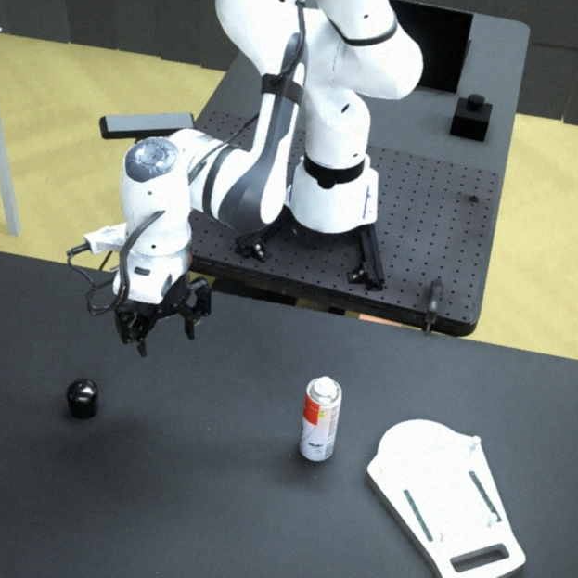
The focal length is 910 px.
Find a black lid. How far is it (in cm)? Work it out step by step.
Location: (85, 398)
Opposite edges: (80, 378), (86, 419)
Size in the image = sqrt((86 - 80)^2 + (419 - 378)^2) = 41 px
Physical size ≈ 6.6 cm
Depth = focal length * physical size / size in the image = 910 * 6.6 / 41 = 146.5 cm
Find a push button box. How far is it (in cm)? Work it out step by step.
Location: (471, 115)
Opposite edges: (466, 138), (477, 94)
Size in the image = sqrt((477 - 466)^2 + (138 - 94)^2) = 45 px
Physical size ≈ 9.8 cm
Depth = focal length * physical size / size in the image = 910 * 9.8 / 45 = 198.2 cm
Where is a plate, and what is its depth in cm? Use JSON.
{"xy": [447, 527], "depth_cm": 131.7}
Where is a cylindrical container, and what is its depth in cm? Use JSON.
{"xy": [327, 402], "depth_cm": 131.9}
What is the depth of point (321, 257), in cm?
172.2
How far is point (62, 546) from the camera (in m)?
1.289
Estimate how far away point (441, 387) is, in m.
1.533
